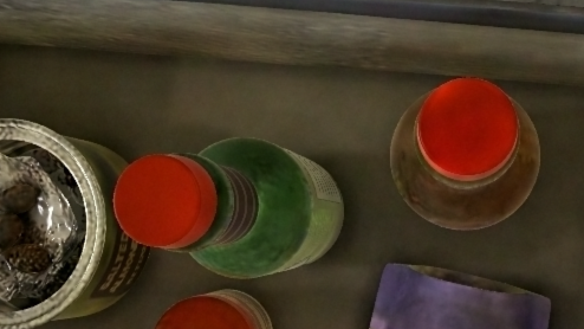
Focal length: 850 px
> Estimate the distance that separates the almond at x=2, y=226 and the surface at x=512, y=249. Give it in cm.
22 centimetres
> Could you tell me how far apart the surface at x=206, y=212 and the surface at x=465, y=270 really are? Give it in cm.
18 centimetres
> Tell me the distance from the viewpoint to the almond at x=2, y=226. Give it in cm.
36 centimetres
